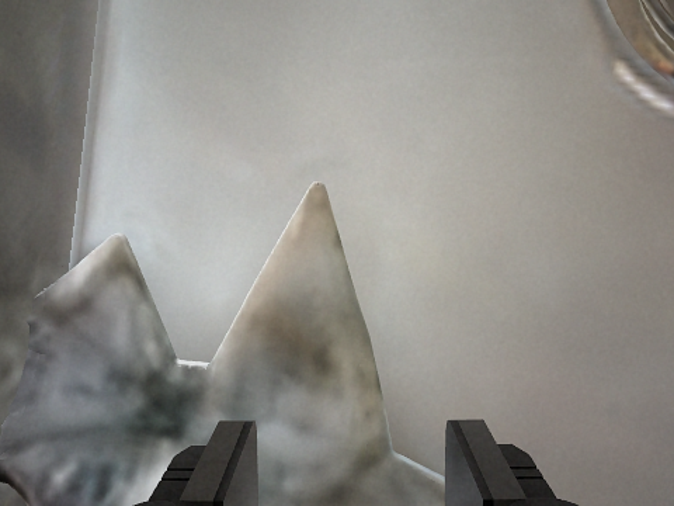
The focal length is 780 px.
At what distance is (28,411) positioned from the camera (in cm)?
25.0

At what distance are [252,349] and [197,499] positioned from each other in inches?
5.26

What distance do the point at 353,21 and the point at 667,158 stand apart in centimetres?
10.4

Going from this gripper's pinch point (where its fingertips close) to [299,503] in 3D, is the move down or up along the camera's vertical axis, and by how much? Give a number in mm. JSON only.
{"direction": "down", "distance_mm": 33}

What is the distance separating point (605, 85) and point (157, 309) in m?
0.16

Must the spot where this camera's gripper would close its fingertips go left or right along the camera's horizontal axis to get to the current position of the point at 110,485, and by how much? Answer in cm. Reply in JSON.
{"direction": "left", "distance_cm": 7.6}

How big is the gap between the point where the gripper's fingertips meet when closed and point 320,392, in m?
0.10

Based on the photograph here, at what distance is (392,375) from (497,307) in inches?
1.59

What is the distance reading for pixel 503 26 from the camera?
233 mm

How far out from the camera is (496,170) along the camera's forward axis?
0.24 metres

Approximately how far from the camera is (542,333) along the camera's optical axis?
0.794 ft

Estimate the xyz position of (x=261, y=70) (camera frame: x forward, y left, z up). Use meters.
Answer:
(0.239, 0.023, 0.056)

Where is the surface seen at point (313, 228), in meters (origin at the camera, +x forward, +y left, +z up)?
(0.242, 0.007, 0.008)

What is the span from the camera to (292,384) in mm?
246

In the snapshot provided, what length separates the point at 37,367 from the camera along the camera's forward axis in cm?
25.2

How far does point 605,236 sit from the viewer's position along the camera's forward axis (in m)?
0.24

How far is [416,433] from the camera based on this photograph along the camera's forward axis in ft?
0.82

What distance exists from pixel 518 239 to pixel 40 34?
0.498ft

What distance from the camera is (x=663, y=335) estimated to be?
236 mm

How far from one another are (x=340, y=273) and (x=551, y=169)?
7.3cm

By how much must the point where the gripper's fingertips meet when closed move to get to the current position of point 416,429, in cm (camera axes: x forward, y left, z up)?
(10.4, -2.3, -1.4)

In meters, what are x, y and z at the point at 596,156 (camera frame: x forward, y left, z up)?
(0.235, -0.079, 0.029)
